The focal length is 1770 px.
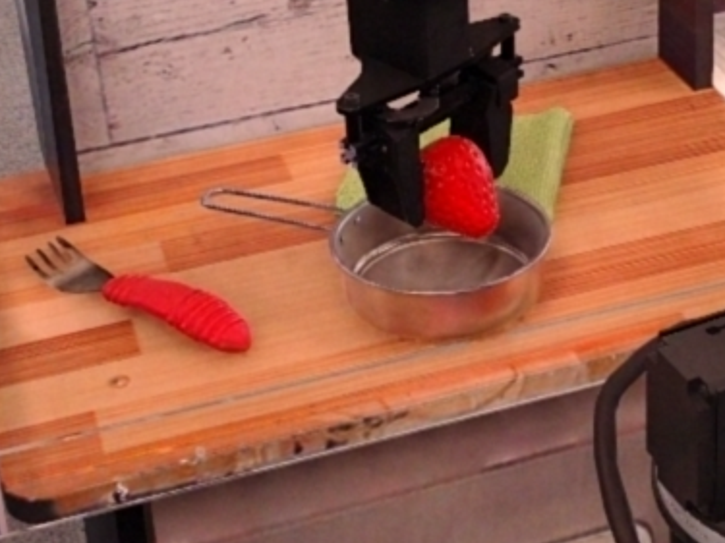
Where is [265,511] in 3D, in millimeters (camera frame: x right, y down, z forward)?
(-40, 101, 749)

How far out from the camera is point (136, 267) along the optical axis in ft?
2.694

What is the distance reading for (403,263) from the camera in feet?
2.636

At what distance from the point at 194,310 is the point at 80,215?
12.4 cm

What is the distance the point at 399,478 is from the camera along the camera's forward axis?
76.1 centimetres

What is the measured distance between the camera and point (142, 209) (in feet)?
2.839

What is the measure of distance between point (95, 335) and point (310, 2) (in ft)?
0.704

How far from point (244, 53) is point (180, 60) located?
0.106 ft

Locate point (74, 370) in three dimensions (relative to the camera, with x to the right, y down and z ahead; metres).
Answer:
(-0.122, 0.042, 0.757)

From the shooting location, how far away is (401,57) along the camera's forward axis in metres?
0.721

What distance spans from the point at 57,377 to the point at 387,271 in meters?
0.154

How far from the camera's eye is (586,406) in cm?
77.1

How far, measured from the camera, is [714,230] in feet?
2.645

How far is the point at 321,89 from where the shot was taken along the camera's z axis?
2.991ft

